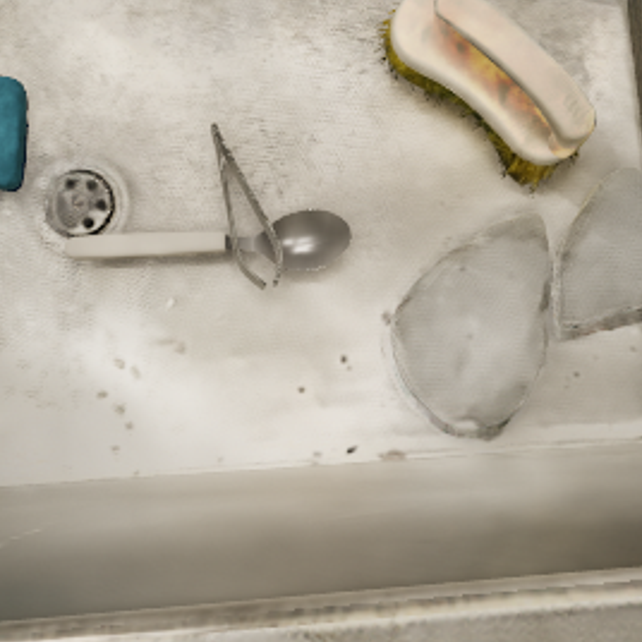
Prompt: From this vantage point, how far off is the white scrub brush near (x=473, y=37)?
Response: Approximately 20.5 in.

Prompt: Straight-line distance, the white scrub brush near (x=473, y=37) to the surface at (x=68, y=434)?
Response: Approximately 13.6 in.

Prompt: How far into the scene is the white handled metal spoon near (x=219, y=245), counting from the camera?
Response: Approximately 22.1 in.

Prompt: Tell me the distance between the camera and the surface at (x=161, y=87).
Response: Approximately 23.0 in.

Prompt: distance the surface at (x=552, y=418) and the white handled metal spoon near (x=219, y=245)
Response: Approximately 9.4 in.

